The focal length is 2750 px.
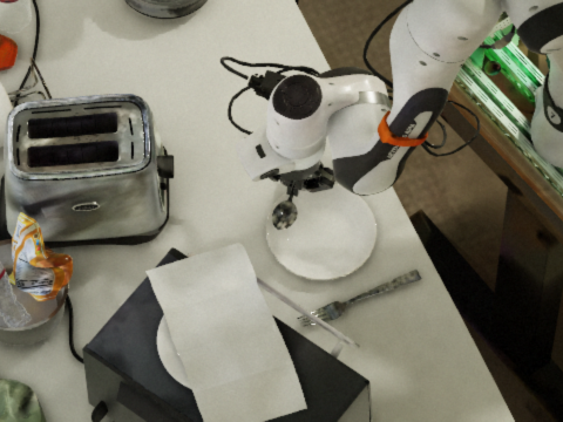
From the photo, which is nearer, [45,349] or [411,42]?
[411,42]

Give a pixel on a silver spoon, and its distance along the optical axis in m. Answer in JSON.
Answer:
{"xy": [284, 217], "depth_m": 4.211}

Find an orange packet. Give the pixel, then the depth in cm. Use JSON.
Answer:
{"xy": [34, 266], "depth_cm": 409.2}

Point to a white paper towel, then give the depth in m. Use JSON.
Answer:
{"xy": [212, 349], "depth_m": 3.913}

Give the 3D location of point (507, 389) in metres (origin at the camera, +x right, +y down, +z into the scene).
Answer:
(0.407, 0.322, 4.956)

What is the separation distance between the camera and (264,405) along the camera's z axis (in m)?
3.883

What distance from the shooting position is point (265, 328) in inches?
154.78

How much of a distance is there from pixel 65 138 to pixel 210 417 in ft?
1.725

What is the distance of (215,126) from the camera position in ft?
14.262

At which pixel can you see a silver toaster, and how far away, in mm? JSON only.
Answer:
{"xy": [97, 163], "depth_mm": 4102}

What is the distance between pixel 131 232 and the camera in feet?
13.830

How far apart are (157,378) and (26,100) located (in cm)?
65.8

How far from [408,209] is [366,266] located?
2.988 ft

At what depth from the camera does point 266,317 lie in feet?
12.917

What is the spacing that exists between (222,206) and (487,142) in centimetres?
45.4

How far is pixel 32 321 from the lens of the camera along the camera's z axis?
416.6 centimetres

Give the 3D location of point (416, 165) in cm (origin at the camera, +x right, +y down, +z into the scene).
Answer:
(25.5, -8.5, 517.6)

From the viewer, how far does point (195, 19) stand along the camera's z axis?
14.575ft

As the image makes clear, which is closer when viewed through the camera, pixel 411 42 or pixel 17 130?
pixel 411 42

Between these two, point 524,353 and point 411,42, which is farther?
point 524,353

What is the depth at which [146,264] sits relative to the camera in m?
4.227
